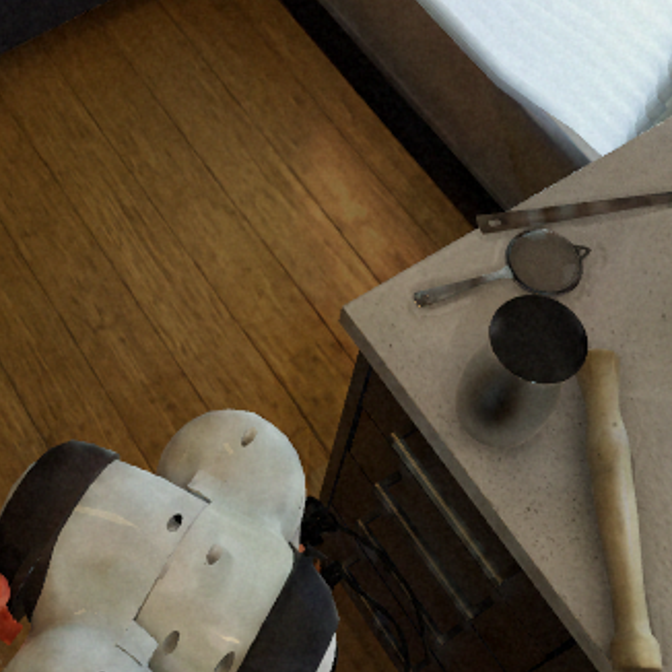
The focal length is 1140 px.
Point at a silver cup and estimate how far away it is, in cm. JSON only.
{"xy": [499, 386], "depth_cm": 95.6}
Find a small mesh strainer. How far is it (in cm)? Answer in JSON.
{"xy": [553, 275], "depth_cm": 111.8}
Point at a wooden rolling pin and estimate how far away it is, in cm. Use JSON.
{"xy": [602, 380], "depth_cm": 103.9}
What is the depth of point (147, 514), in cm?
66.5
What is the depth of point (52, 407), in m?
2.04
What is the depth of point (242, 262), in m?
2.19
